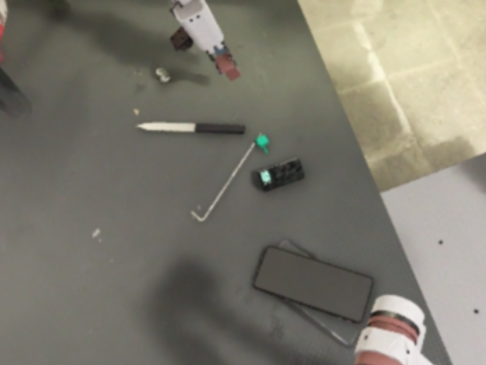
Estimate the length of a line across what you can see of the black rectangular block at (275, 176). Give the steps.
Real size ≈ 7.6 cm
Edges: (259, 182), (302, 167)
Apparent size = √((302 − 259)² + (182 − 167)²) = 46 px
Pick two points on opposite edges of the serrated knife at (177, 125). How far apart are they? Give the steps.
Real size ≈ 19.4 cm
Edges: (139, 124), (245, 129)
Apparent size = √((245 − 139)² + (129 − 124)²) = 106 px
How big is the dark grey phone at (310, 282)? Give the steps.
Real size ≈ 17.8 cm
Edges: (259, 265), (368, 302)
Apparent size = √((368 − 259)² + (302 − 265)²) = 115 px
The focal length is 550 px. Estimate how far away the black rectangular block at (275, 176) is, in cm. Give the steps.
Distance = focal length × real size ÷ apparent size = 550 × 7.6 ÷ 46 = 90.9 cm
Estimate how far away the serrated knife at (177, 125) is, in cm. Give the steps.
Distance = focal length × real size ÷ apparent size = 550 × 19.4 ÷ 106 = 100.7 cm
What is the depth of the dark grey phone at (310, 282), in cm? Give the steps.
Distance = focal length × real size ÷ apparent size = 550 × 17.8 ÷ 115 = 85.1 cm
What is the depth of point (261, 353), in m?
0.821
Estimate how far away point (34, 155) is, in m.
0.977
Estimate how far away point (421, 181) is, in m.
1.522
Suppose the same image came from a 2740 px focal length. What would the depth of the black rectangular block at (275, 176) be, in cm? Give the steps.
Distance = focal length × real size ÷ apparent size = 2740 × 7.6 ÷ 46 = 452.7 cm
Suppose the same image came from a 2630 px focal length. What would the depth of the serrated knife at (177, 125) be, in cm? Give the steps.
Distance = focal length × real size ÷ apparent size = 2630 × 19.4 ÷ 106 = 481.3 cm
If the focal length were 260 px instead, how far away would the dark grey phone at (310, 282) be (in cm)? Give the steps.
Distance = focal length × real size ÷ apparent size = 260 × 17.8 ÷ 115 = 40.2 cm
